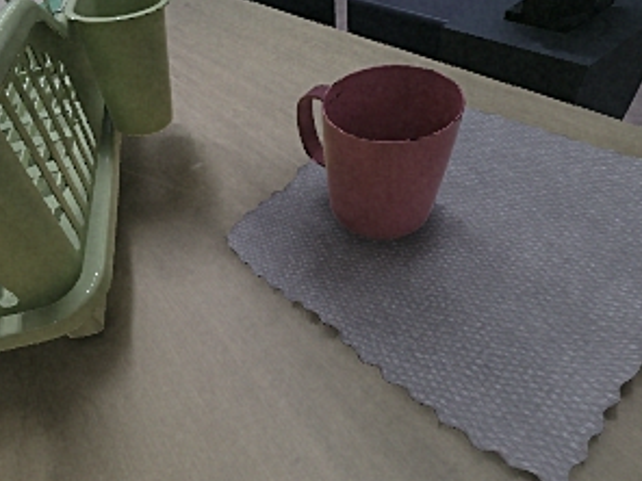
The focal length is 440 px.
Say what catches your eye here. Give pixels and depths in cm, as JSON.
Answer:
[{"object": "pink cup", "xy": [387, 109], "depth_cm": 31.4}, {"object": "grey cloth", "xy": [473, 308], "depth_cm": 28.7}, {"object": "light green cutlery holder", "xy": [120, 55], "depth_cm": 25.1}]

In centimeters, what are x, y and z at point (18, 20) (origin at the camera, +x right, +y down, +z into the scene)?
(-14.3, -10.5, 16.9)

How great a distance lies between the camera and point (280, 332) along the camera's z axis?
0.279 meters

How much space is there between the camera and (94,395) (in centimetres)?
25.1

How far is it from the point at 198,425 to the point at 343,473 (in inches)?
3.07

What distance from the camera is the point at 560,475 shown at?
0.235 m

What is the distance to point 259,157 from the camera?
15.07 inches

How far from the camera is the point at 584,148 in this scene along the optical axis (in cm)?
36.6

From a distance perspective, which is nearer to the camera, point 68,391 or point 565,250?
point 68,391

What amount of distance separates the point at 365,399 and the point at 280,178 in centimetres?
18.2

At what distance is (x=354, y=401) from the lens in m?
0.254

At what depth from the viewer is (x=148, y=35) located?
253mm

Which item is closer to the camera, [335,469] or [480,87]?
[335,469]

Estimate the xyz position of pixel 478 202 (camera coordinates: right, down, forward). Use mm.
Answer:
(97, -28, 337)

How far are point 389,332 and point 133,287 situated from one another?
0.174 meters

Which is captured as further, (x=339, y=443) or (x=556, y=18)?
(x=556, y=18)

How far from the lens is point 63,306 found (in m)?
0.214

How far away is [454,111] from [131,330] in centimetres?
24.4
